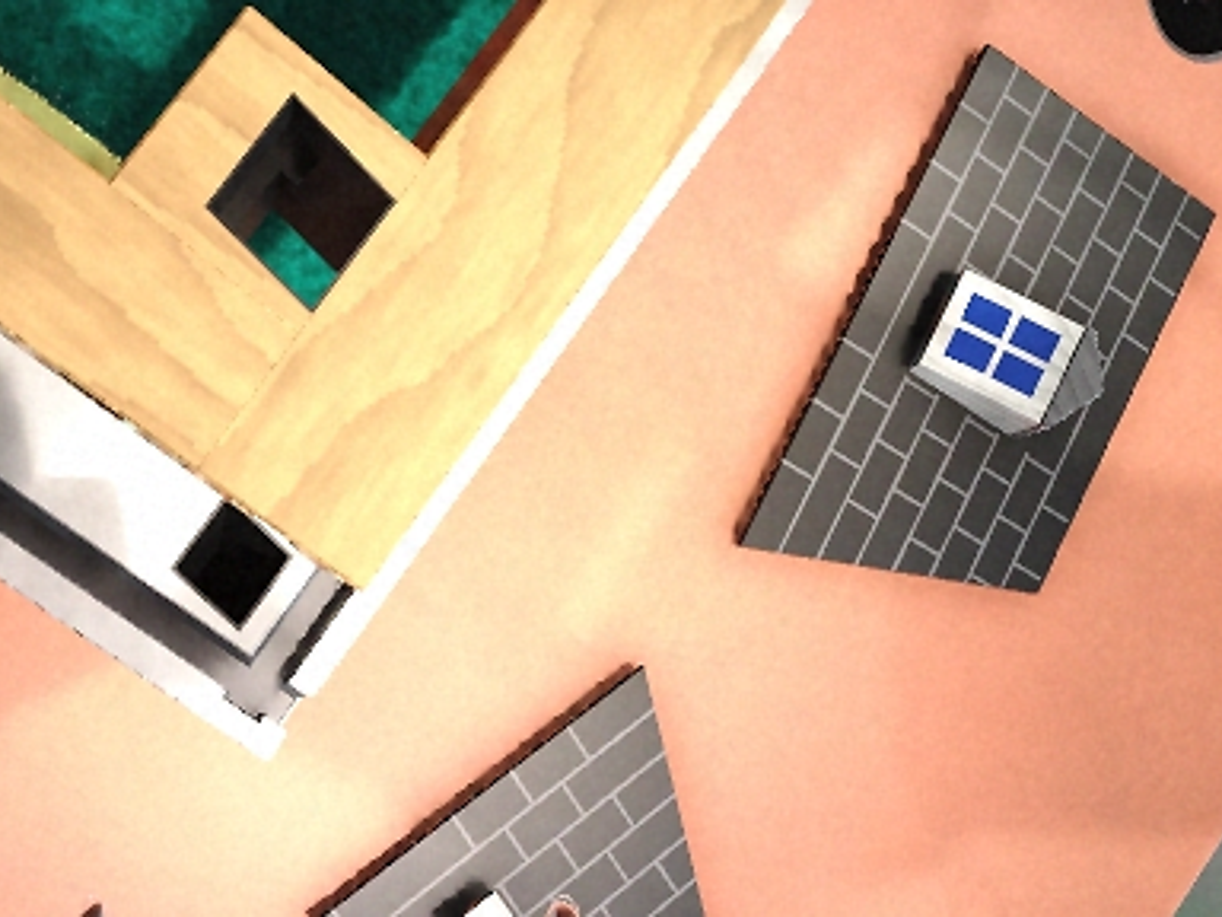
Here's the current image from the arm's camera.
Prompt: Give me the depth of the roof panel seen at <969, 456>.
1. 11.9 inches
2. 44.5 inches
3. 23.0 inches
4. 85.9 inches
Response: 1

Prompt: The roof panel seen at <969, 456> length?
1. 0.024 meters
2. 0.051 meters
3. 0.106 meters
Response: 3

